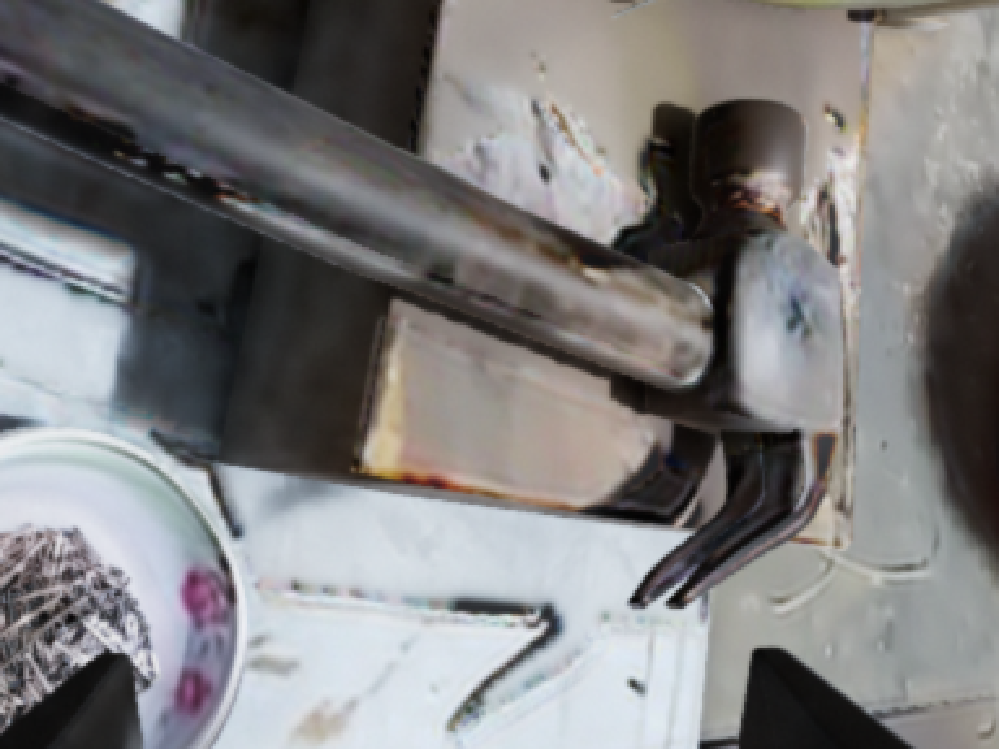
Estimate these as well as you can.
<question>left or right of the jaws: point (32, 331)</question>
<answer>left</answer>
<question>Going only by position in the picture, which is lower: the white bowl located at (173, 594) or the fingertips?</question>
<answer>the fingertips</answer>
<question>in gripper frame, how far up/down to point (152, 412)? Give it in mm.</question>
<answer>down by 81 mm</answer>
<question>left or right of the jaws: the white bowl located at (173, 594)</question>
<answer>left</answer>
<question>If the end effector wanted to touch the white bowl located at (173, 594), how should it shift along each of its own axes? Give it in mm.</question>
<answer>left by 76 mm, then down by 124 mm, then forward by 166 mm</answer>
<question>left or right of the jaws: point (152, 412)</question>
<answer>left</answer>
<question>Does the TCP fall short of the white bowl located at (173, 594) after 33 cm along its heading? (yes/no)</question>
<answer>no</answer>
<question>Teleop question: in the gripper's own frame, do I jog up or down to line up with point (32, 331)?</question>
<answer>down</answer>
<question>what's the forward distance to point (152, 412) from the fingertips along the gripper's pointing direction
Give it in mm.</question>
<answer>196 mm</answer>
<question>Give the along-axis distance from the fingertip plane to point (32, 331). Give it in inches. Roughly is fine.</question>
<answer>8 in</answer>
